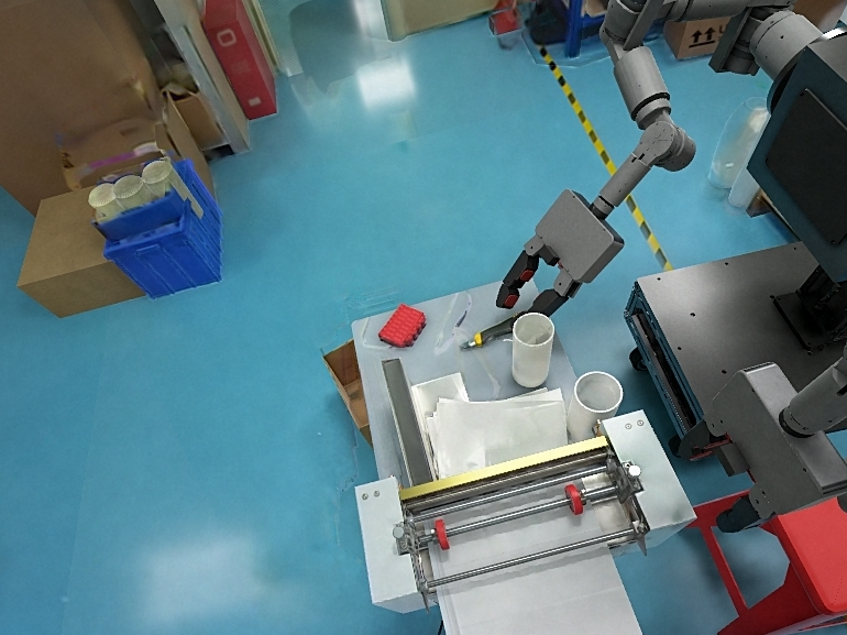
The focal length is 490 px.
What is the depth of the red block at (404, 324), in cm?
131.0
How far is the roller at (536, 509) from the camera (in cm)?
81.0
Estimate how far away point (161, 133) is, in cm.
220.4
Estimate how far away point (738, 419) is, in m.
0.679
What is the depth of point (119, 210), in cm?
200.5
